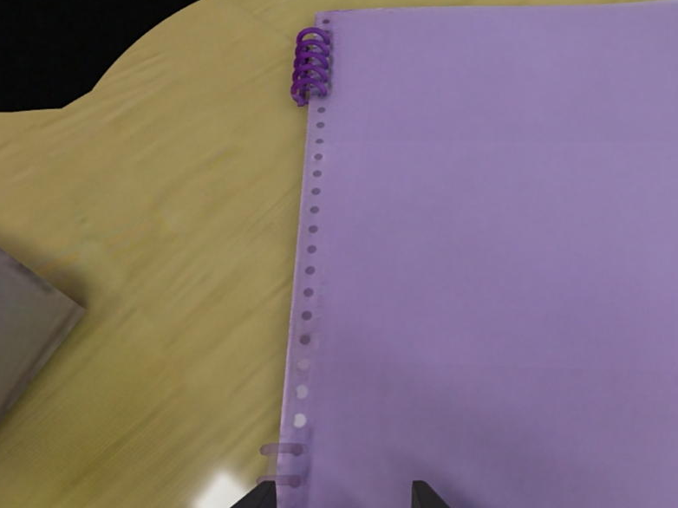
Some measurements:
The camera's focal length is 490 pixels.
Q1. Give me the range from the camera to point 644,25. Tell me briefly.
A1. That's 248 mm.

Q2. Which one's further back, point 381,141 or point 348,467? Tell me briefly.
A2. Point 381,141 is further away.

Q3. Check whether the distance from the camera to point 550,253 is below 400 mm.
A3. Yep.

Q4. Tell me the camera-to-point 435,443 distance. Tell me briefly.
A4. Somewhere near 160 mm.

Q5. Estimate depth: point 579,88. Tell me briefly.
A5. 230 mm, roughly.

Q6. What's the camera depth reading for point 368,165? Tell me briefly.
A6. I'd say 219 mm.

